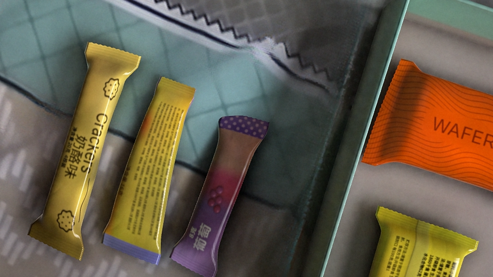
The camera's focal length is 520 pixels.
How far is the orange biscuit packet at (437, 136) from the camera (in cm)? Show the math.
Physical span ≈ 5.4 cm
Opposite edges: (428, 171), (453, 82)
Apparent span = √((453 - 428)² + (171 - 82)²) = 92 px
Distance = focal length × physical span / apparent span = 520 × 5.4 / 92 = 30.5 cm
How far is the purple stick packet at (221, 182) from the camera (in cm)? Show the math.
Physical span ≈ 9.8 cm
Opposite edges: (190, 270), (246, 115)
Apparent span = √((246 - 190)² + (270 - 115)²) = 165 px
Distance = focal length × physical span / apparent span = 520 × 9.8 / 165 = 30.9 cm
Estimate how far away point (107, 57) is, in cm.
31.7
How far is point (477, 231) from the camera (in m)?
0.32
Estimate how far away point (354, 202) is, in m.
0.32
